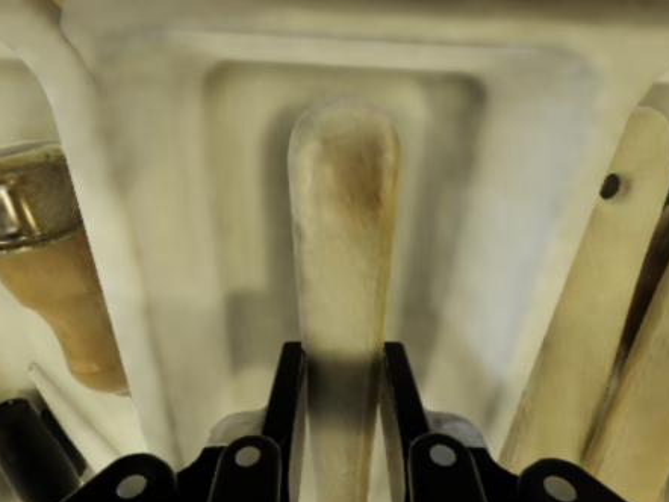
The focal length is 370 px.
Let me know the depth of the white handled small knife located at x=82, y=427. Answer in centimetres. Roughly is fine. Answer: around 15 cm
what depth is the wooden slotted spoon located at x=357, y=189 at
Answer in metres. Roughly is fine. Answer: around 0.09 m
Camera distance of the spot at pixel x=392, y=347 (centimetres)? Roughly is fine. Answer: around 11 cm
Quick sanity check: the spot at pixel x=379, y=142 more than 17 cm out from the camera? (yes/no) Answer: no
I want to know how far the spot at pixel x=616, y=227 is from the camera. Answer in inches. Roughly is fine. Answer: around 4 in
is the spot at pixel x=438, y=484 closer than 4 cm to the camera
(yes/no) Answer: no
